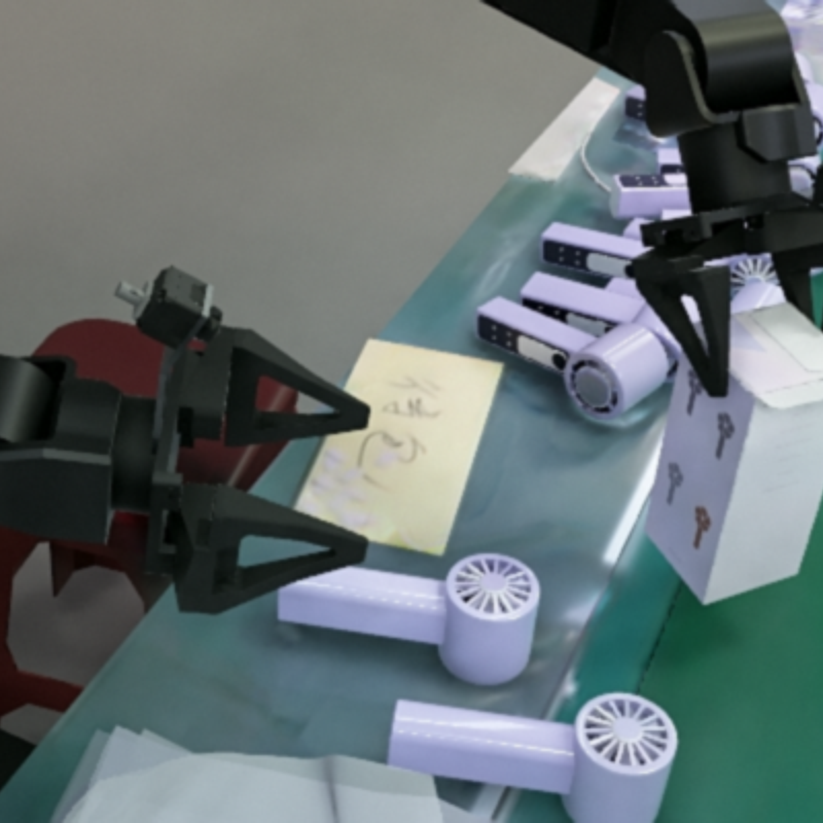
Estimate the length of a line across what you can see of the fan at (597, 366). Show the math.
Physical size ≈ 13.3 cm
Edge pixels: (502, 348), (664, 380)
Size in the image = sqrt((664 - 502)^2 + (380 - 348)^2) = 165 px
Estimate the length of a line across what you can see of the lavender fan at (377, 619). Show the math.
Physical size ≈ 15.7 cm
Edge pixels: (277, 619), (534, 619)
Size in the image = 534 - 277 = 257 px
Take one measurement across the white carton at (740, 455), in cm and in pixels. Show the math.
Physical size ≈ 18.2 cm
Edge pixels: (692, 590), (795, 306)
Size in the image = sqrt((795 - 692)^2 + (590 - 306)^2) = 302 px
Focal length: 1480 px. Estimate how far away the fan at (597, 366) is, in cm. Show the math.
Distance = focal length * physical size / size in the image = 1480 * 13.3 / 165 = 119.3 cm
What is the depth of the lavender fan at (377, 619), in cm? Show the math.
Distance = focal length * physical size / size in the image = 1480 * 15.7 / 257 = 90.4 cm
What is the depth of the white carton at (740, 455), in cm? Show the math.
Distance = focal length * physical size / size in the image = 1480 * 18.2 / 302 = 89.2 cm
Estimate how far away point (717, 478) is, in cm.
84.8
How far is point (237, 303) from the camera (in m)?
2.480
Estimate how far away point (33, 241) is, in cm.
256.2
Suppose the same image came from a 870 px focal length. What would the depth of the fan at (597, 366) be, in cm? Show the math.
Distance = focal length * physical size / size in the image = 870 * 13.3 / 165 = 70.1 cm
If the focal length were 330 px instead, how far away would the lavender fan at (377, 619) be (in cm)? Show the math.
Distance = focal length * physical size / size in the image = 330 * 15.7 / 257 = 20.2 cm
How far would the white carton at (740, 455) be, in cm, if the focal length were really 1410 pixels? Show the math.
Distance = focal length * physical size / size in the image = 1410 * 18.2 / 302 = 85.0 cm
